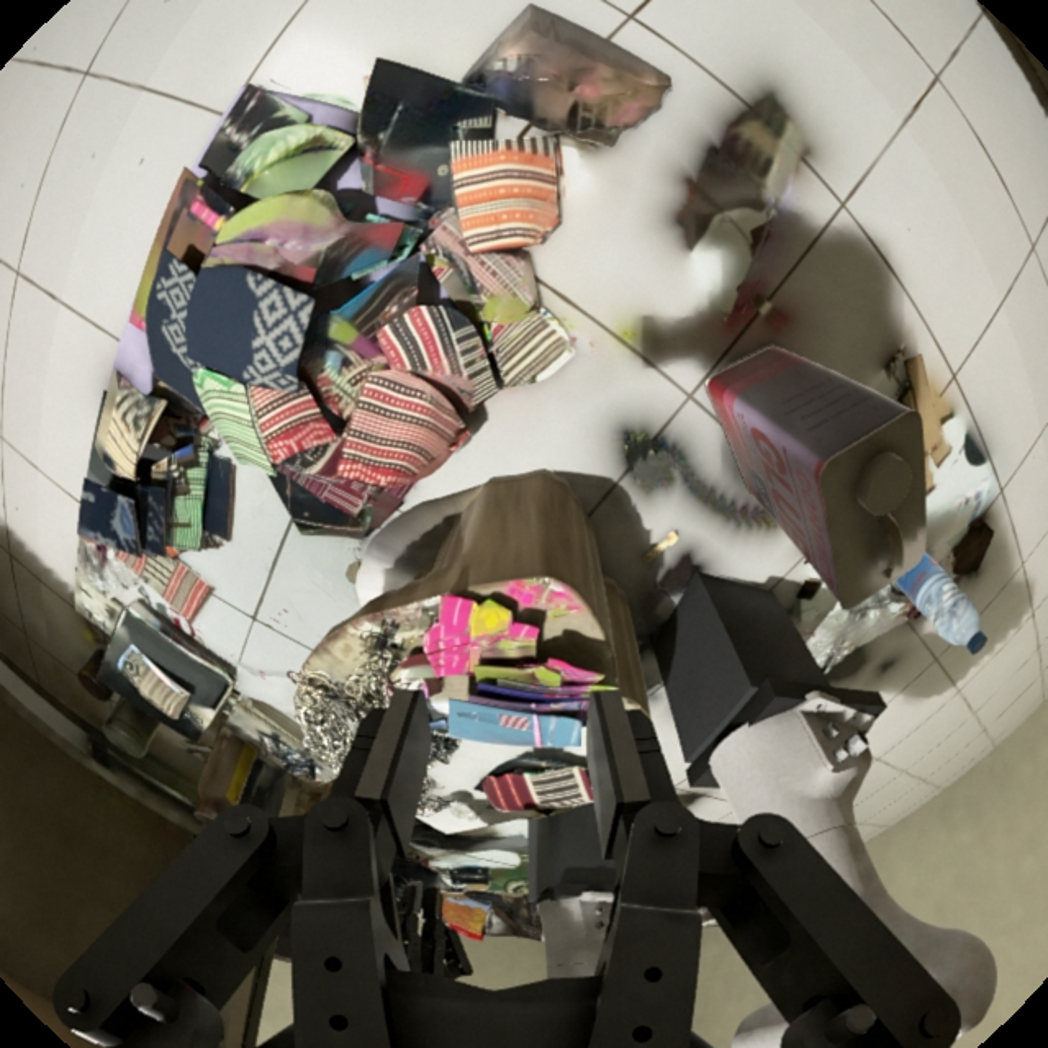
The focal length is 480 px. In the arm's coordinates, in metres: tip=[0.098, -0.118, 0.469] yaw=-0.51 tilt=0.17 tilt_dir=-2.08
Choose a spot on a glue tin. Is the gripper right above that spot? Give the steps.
Glue tin: at (821, 431)
Going straight down, the gripper lands at: (520, 375)
Offset right in the picture ≈ 0.221 m
Offset up in the picture ≈ 0.010 m (measured parallel to the ground, though from here the point appears below the landing spot)
Picture right, in the arm's axes = (cos(yaw), sin(yaw)) = (cos(-0.51), sin(-0.51)) = (0.873, -0.488)
Picture up, in the arm's axes = (-sin(yaw), cos(yaw)) = (0.488, 0.873)
Move = offset right · picture right + offset up · picture up = 0.221 · (0.873, -0.488) + 0.010 · (0.488, 0.873) = (0.198, -0.099) m
Goal = tip + move = (0.098, -0.118) + (0.198, -0.099) = (0.296, -0.217) m
Length of the move = √(0.198² + (-0.099)²) = 0.221 m
Lined up (within 0.02 m)? 0.221 ≥ 0.02, so no
